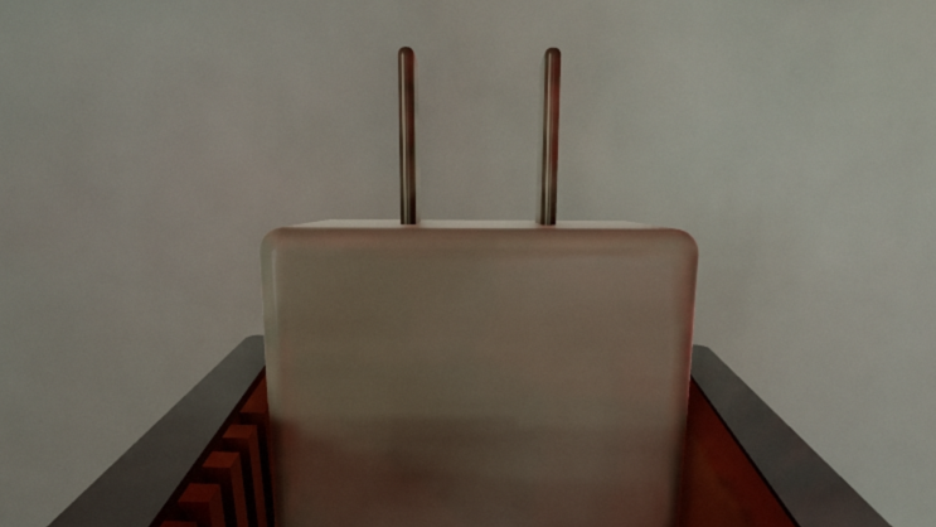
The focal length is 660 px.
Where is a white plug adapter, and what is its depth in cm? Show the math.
Pixel: (491, 409)
Endpoints: (265, 370), (690, 370)
Size in the image = 690 − 265 = 425 px
Actual size ≈ 3.4 cm
Depth = focal length × actual size / size in the image = 660 × 3.4 / 425 = 5.3 cm
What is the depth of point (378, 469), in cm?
5.5
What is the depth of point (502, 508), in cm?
5.6
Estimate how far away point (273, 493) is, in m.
0.056
